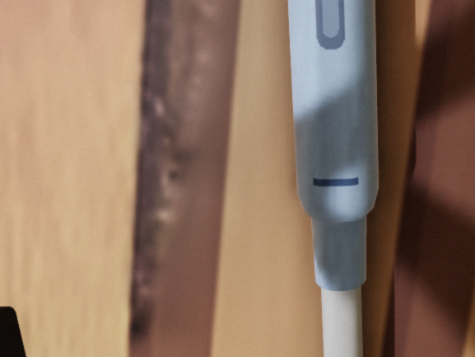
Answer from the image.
Q: What's the distance between the gripper's fingertips and the light blue cleaning pen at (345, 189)?
A: Something like 3.1 centimetres.
Q: How far from the camera would you say the point at (373, 187) is?
A: Depth: 14.6 centimetres.
Q: Which way is the point at (373, 187) from the fingertips, left or right, and how far?
A: Probably 0.2 centimetres right.
